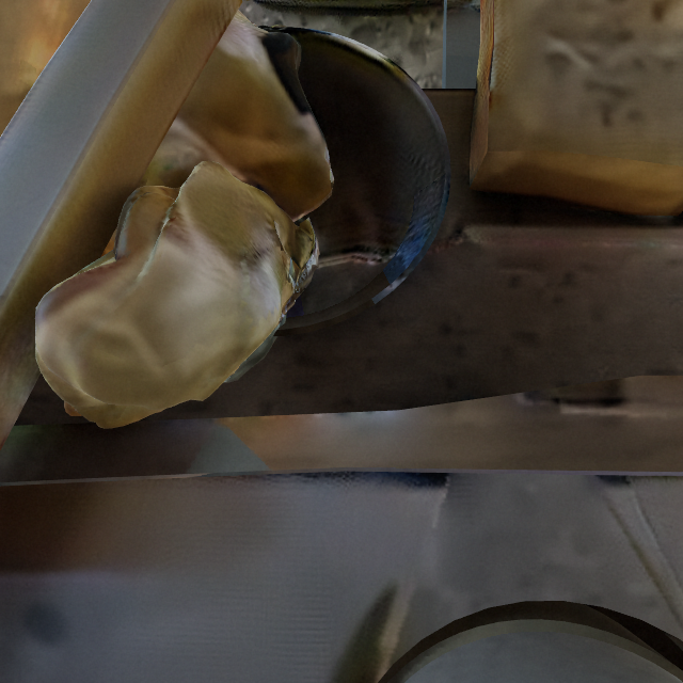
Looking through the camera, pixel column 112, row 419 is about 5.1 inches away.
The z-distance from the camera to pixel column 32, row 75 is 7.2 inches.
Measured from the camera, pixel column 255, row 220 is 6.4 inches away.
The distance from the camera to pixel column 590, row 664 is 3.8 inches.
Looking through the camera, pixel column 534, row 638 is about 4.3 inches away.
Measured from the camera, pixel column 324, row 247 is 8.9 inches away.
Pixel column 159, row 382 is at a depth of 4.6 inches.
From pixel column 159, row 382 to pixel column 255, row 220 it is 2.8 inches.
